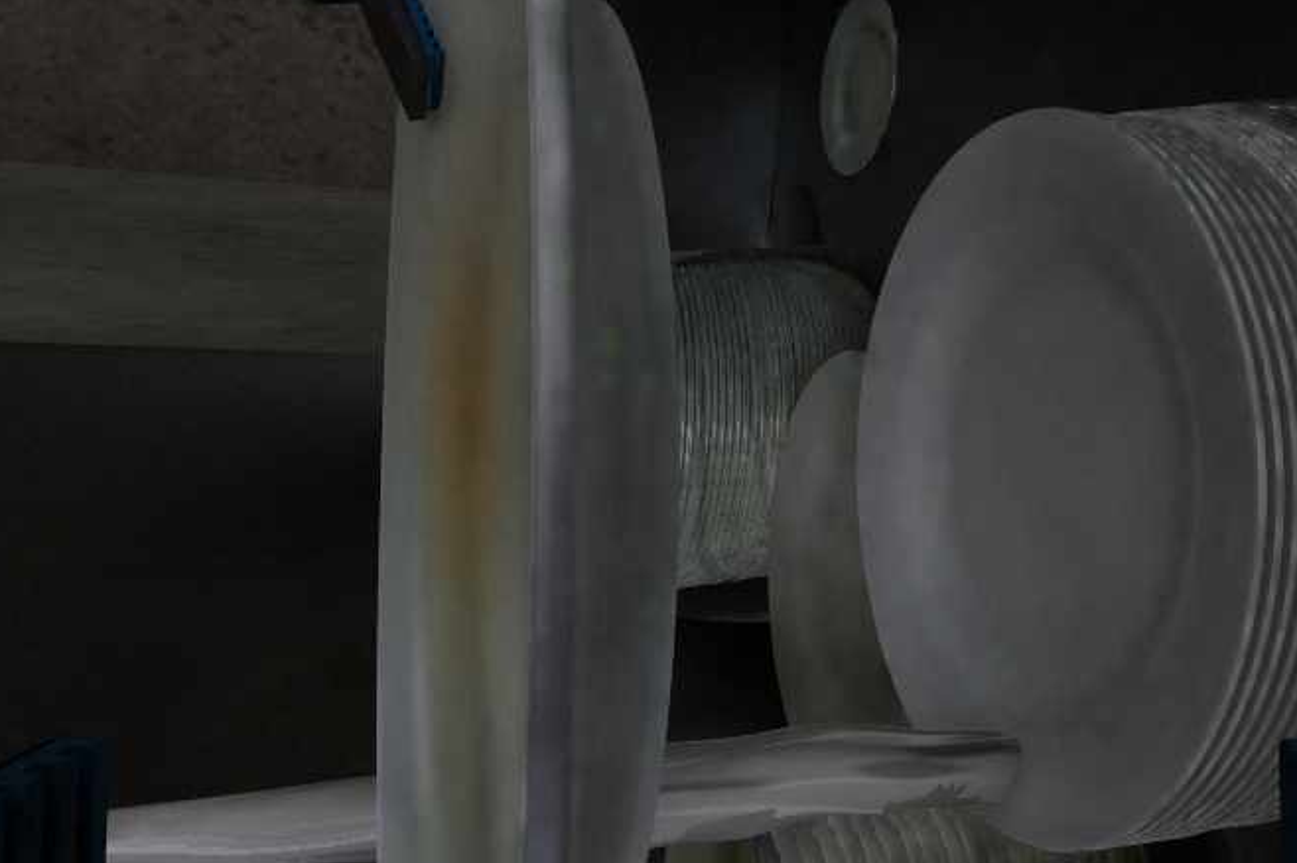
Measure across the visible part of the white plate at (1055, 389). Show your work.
True span ≈ 23.9 cm
Opposite edges: (1042, 108), (1081, 850)
Apparent span = sqrt((1081 - 1042)^2 + (850 - 108)^2) = 743 px
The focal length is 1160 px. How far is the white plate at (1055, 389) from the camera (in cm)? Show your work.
Depth = focal length * true span / apparent span = 1160 * 23.9 / 743 = 37.3 cm
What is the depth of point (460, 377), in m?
0.275
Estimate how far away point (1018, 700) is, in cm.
41.3
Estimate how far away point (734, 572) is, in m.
0.819
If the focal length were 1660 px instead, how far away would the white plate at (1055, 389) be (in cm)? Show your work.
Depth = focal length * true span / apparent span = 1660 * 23.9 / 743 = 53.4 cm
